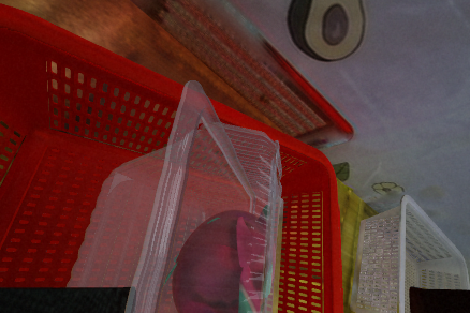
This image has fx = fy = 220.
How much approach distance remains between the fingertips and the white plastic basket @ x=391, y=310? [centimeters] 27.7 centimeters
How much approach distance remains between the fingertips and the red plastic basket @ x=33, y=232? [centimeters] 10.4 centimeters
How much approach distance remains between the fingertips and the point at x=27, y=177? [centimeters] 10.2 centimeters
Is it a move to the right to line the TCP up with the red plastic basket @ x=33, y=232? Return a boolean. false
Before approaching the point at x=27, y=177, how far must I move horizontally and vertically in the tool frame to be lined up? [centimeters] 19.7 centimeters to the left, then 5.2 centimeters up
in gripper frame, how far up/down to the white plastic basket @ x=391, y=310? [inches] 5.3 inches down
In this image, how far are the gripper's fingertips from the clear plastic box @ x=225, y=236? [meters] 0.028 meters
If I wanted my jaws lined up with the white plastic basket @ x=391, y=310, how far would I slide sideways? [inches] 7.3 inches to the right
